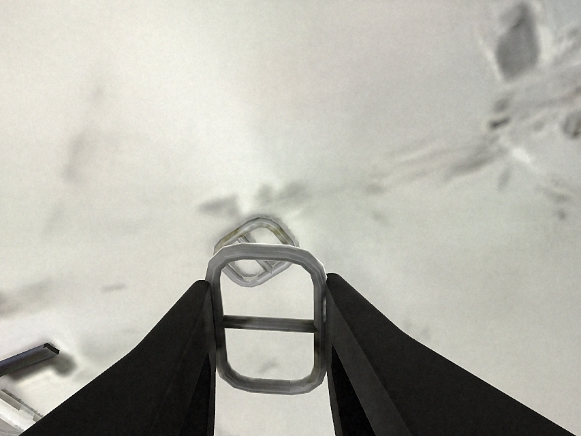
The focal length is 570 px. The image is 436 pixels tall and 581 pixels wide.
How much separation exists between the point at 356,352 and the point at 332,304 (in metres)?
0.019

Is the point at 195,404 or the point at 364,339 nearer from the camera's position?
the point at 364,339

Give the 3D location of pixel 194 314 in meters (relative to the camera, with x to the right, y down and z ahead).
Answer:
(-0.016, 0.016, 0.092)

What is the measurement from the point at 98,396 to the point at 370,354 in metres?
0.034

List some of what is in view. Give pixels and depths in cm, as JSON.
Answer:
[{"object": "small buckle", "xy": [275, 389], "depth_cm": 12.1}, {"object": "short white strip", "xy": [4, 410], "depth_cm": 18.8}]

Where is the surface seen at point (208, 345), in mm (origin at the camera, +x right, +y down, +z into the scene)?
(-15, 23, 103)

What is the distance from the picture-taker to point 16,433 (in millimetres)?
191

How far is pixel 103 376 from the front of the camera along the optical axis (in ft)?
0.232

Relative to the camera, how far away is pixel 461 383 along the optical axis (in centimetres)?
6.6

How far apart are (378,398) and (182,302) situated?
4.1cm

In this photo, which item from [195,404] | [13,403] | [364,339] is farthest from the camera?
[13,403]

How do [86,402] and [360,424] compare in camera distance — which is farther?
[360,424]

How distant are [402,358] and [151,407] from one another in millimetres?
32

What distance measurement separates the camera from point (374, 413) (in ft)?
0.238

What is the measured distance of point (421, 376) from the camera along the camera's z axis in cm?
6.8

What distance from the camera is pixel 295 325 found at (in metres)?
0.113

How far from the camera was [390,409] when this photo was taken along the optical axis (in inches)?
2.52

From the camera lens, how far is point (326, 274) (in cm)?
11.1
